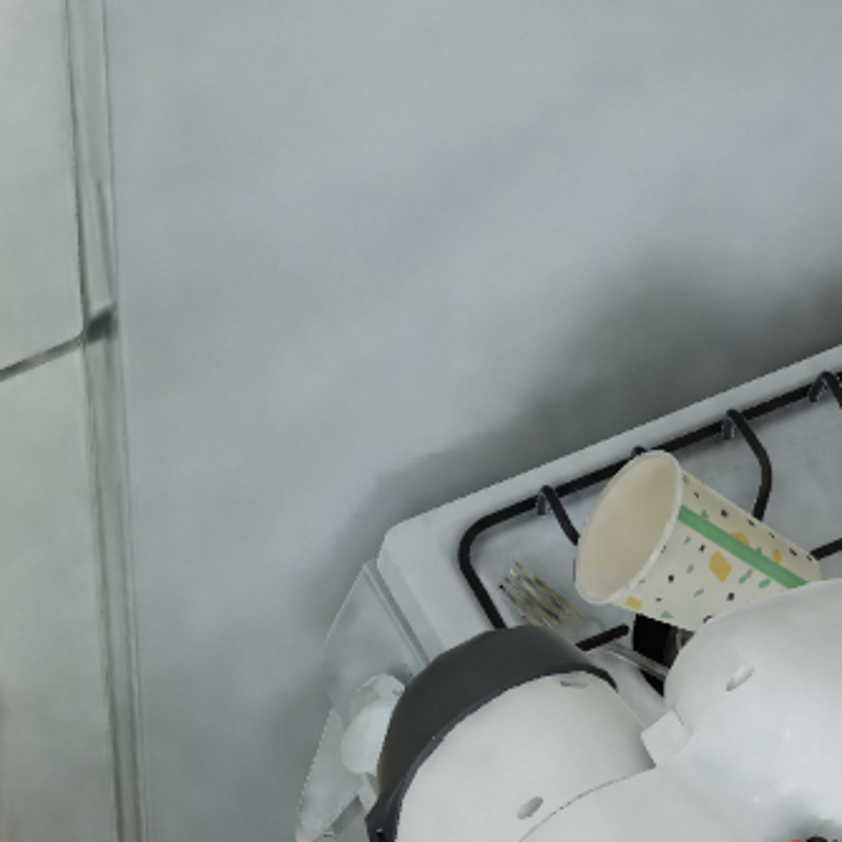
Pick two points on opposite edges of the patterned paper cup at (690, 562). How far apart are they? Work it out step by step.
Real size ≈ 7.4 cm
Endpoints: (651, 618), (733, 504)
Size in pixels = √((733 − 651)² + (618 − 504)²) = 140 px
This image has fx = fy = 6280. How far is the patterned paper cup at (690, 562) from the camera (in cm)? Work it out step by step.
Distance = focal length × real size ÷ size in pixels = 6280 × 7.4 ÷ 140 = 331.9 cm
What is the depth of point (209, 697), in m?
3.591
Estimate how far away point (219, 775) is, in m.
3.665
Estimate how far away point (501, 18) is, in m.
3.206
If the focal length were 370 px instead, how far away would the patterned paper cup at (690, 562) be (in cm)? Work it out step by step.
Distance = focal length × real size ÷ size in pixels = 370 × 7.4 ÷ 140 = 19.6 cm
